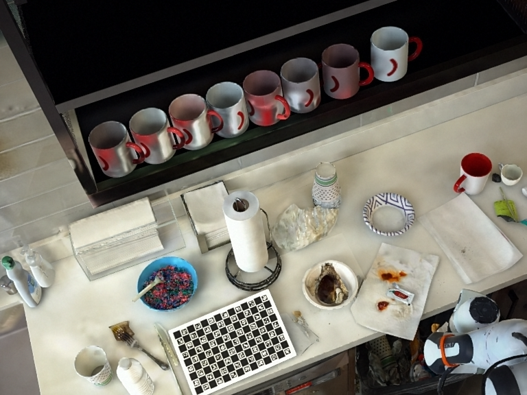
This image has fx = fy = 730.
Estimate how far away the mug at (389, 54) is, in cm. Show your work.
Physical size: about 12.1 cm
Edges: (377, 78), (403, 29)
Size in pixels = sqrt((403 - 377)^2 + (78 - 29)^2) = 55 px
Distance = focal length * physical size / size in pixels = 730 * 12.1 / 55 = 160.6 cm
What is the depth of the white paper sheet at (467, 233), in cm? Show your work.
Physical size: about 26.4 cm
Edges: (445, 203), (496, 273)
Size in pixels = sqrt((496 - 445)^2 + (273 - 203)^2) = 87 px
Distance = focal length * physical size / size in pixels = 730 * 26.4 / 87 = 221.5 cm
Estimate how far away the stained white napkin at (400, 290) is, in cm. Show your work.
Physical size: about 17.9 cm
Edges: (364, 279), (426, 299)
Size in pixels = sqrt((426 - 364)^2 + (299 - 279)^2) = 65 px
Distance = focal length * physical size / size in pixels = 730 * 17.9 / 65 = 201.0 cm
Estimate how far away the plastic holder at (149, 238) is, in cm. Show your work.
Physical size: about 30.6 cm
Edges: (75, 258), (177, 222)
Size in pixels = sqrt((177 - 75)^2 + (258 - 222)^2) = 108 px
Distance = focal length * physical size / size in pixels = 730 * 30.6 / 108 = 206.8 cm
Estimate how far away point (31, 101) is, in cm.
174.1
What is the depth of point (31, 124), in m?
1.80
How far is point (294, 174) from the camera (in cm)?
232.9
